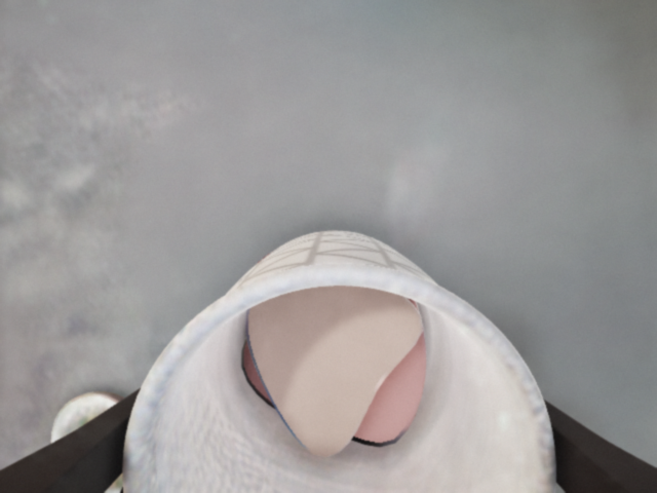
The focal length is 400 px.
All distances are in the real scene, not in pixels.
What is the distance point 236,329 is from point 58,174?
0.106m

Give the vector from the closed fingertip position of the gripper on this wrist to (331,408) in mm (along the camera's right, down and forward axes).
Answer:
(-1, 16, 25)

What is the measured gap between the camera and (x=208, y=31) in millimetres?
167

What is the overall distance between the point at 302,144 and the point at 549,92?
105 millimetres

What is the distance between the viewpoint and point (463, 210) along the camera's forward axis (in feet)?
0.566

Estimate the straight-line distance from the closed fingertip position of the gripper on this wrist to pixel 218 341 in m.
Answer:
0.038

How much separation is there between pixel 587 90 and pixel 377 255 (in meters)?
0.137

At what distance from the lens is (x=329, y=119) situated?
0.170 metres

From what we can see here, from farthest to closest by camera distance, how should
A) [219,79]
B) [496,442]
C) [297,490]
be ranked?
[219,79] > [297,490] > [496,442]

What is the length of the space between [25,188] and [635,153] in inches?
10.24

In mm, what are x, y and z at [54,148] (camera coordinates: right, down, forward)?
(-117, -42, 172)

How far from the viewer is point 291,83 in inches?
6.64

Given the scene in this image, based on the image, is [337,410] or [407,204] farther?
[407,204]

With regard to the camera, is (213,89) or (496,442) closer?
(496,442)

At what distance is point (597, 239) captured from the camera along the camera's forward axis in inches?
6.82

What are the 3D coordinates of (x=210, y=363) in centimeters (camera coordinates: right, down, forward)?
(-3.3, 3.3, 11.5)

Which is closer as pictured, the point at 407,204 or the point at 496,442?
the point at 496,442

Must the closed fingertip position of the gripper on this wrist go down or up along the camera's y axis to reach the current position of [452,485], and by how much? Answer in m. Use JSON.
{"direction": "down", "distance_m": 0.023}

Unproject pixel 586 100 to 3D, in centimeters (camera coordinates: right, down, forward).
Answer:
(10.7, -6.1, 16.8)

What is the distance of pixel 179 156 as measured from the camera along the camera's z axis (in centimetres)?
17.2

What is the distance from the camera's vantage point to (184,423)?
92mm

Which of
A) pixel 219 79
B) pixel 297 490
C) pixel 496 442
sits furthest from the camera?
pixel 219 79

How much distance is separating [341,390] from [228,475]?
0.137ft

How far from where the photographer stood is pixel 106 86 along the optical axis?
16.9 centimetres

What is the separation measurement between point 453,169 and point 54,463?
0.521 feet

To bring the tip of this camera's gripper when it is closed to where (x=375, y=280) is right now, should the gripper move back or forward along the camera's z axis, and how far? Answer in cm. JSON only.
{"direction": "back", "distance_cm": 3.8}

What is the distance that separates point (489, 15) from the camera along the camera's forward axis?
0.543 feet
